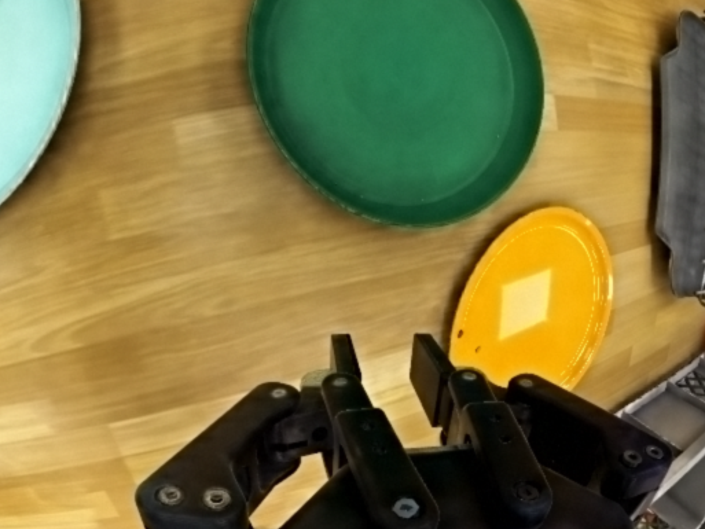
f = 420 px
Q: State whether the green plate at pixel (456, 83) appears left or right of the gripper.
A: right
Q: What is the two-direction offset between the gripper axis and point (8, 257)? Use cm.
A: left by 19.5 / up by 3.7
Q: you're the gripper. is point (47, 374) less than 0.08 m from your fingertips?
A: Nope
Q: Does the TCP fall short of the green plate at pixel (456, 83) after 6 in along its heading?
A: Nope
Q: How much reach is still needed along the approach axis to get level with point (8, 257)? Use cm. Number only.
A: 3.8
